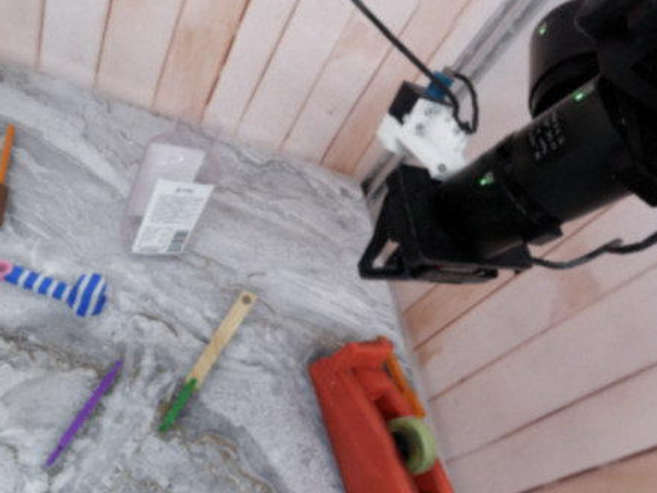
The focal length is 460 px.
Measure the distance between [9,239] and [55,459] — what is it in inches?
7.21

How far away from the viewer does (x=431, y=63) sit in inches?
24.16

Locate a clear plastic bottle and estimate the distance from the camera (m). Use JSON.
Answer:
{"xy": [167, 167], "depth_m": 0.344}

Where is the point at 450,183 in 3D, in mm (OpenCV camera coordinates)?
(73, -38, 286)

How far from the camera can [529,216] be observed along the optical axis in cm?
25.2

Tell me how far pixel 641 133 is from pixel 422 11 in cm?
43.0

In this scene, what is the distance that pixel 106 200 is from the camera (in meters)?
0.44

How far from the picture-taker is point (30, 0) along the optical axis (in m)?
0.48

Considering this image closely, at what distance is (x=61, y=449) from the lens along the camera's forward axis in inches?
11.19

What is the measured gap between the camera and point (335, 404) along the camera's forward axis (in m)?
0.40

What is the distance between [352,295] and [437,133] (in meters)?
0.25

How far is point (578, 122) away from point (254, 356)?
0.31 meters

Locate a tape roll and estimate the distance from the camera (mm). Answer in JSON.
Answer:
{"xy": [407, 440], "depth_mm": 360}

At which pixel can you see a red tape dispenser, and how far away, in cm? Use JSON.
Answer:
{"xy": [370, 477], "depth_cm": 36.1}

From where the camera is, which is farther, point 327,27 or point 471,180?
point 327,27

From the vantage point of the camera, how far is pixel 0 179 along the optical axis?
378 millimetres

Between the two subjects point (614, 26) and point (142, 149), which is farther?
point (142, 149)

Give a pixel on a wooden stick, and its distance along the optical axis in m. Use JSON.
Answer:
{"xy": [194, 377], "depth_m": 0.355}

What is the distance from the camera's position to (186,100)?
23.38 inches

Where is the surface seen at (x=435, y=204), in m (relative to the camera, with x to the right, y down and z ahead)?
(0.065, -0.026, 0.291)

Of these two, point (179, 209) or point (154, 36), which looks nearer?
point (179, 209)
